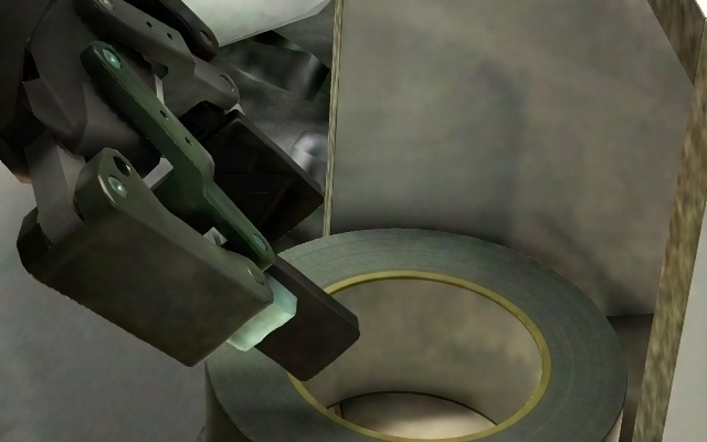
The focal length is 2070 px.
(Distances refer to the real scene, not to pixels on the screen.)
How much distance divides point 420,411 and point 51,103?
0.246m

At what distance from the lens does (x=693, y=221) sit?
12.30 inches

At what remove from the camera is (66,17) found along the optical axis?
0.500 meters

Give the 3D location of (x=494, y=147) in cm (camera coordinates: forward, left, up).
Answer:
(66.9, -4.6, 2.4)

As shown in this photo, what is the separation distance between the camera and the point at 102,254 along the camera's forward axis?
454 millimetres

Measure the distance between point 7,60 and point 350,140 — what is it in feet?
0.704

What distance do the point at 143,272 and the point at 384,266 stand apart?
0.669 feet

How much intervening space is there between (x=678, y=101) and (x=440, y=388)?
0.399ft

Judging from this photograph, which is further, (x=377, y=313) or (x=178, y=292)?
(x=377, y=313)

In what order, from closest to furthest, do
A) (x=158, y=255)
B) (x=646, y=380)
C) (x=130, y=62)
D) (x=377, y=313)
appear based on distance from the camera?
1. (x=646, y=380)
2. (x=158, y=255)
3. (x=130, y=62)
4. (x=377, y=313)

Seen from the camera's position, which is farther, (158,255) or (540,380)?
(540,380)

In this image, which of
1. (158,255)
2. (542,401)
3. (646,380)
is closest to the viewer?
(646,380)

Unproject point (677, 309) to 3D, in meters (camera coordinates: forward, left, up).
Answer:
(0.322, -0.051, -0.014)

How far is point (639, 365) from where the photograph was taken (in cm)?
70.0

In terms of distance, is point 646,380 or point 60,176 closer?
point 646,380

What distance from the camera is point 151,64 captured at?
53.6 centimetres

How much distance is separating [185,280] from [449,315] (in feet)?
0.676

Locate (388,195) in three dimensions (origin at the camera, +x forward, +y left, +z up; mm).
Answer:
(674, -11, 8)

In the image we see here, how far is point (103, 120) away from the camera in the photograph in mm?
478

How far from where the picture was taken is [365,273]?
2.143 ft

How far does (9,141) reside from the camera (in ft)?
1.538

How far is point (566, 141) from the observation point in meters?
0.673

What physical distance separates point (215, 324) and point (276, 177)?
0.311 feet
